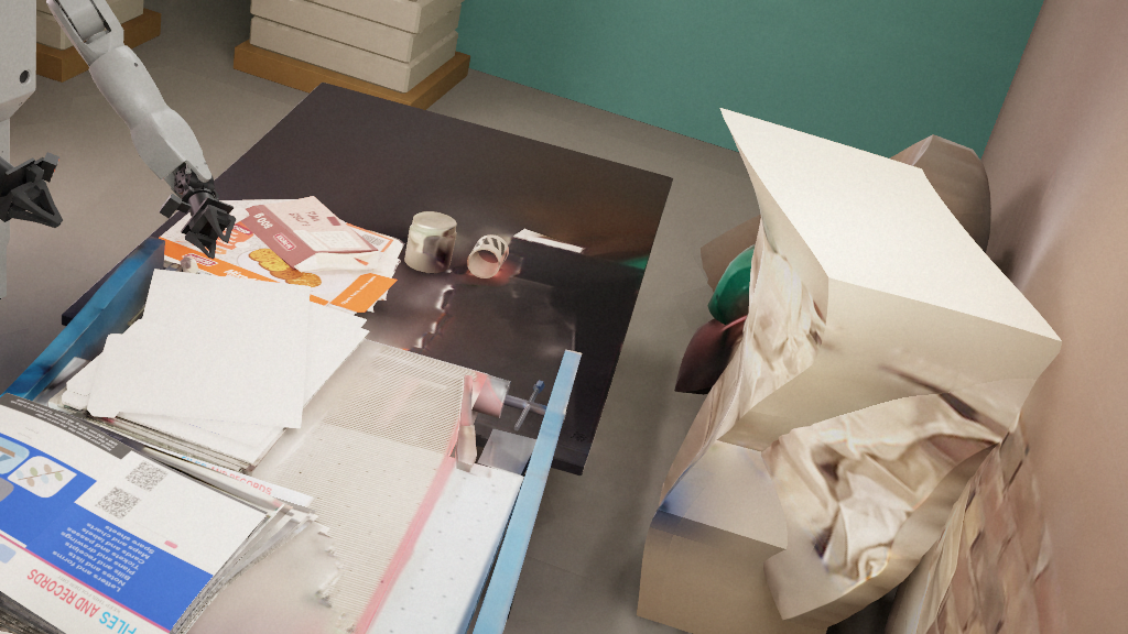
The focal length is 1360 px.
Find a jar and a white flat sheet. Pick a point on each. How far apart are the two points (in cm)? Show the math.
Jar: pixel (434, 251), depth ~ 337.8 cm
White flat sheet: pixel (251, 368), depth ~ 252.6 cm
Offset across the image ~ 36.6 cm
Depth offset = 337.8 - 252.6 = 85.2 cm
Straight-line distance = sqrt(offset across the image**2 + depth offset**2) = sqrt(36.6**2 + 85.2**2) = 92.7 cm
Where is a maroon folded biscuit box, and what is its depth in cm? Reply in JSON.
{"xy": [285, 232], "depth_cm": 313.1}
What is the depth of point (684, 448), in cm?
362.0
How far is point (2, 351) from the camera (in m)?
3.73
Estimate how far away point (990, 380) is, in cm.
260.2
